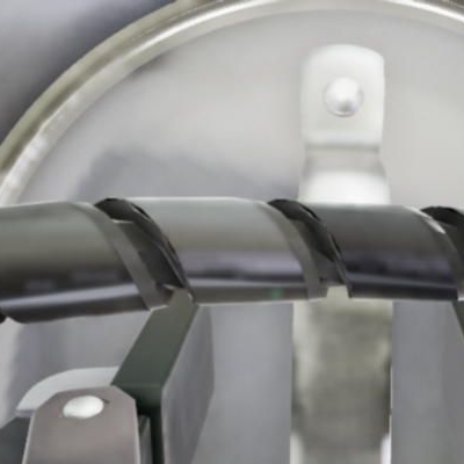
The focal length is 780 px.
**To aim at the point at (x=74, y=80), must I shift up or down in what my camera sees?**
up

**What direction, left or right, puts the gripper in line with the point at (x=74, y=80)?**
left

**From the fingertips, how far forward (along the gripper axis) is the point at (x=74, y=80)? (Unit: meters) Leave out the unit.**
0.044

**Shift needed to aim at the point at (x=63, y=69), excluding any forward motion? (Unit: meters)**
left 0.062 and up 0.039

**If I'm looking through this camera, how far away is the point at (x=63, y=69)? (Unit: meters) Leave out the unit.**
0.178

